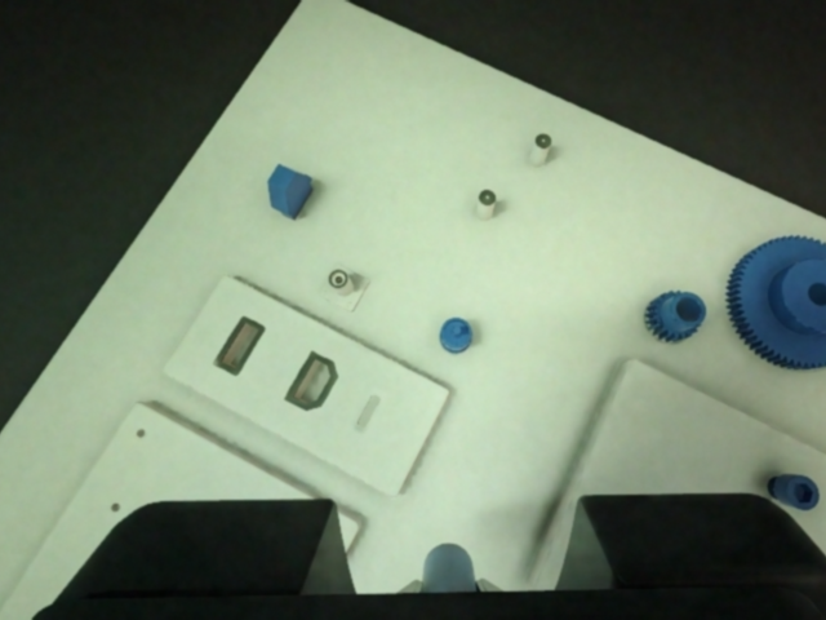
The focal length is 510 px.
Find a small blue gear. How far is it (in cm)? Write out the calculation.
Location: (688, 313)
Edges: (649, 324), (704, 305)
Size in pixels = √((704 - 649)² + (324 - 305)²) = 58 px
Actual size ≈ 2.6 cm
Depth = focal length × actual size / size in pixels = 510 × 2.6 / 58 = 22.9 cm
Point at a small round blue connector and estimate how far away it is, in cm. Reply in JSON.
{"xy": [454, 339], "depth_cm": 22.1}
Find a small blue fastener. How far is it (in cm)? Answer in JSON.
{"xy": [800, 491], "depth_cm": 19.9}
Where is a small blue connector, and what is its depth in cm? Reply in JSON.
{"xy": [284, 190], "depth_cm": 22.1}
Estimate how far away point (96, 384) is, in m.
0.227
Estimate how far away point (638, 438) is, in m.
0.213
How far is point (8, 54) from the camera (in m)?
0.272
